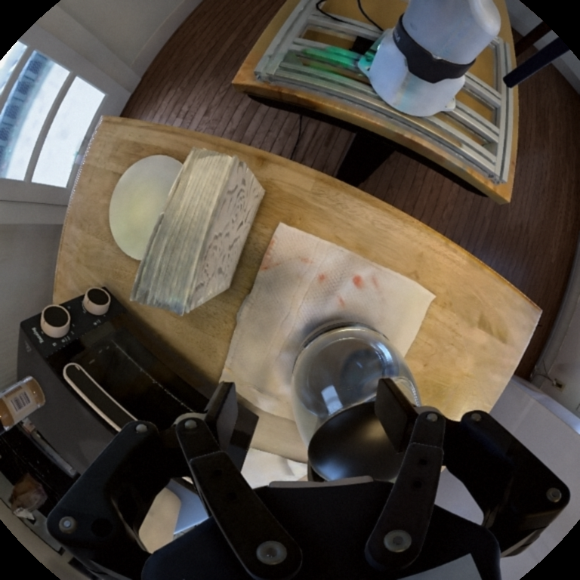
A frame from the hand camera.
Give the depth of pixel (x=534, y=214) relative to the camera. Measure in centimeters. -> 109 centimeters
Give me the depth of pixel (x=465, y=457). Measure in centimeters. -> 7 centimeters
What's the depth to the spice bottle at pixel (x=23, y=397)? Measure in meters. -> 0.17 meters
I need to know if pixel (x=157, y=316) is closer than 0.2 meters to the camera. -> no
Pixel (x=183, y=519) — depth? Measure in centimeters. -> 23 centimeters
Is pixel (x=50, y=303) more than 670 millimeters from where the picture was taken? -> yes
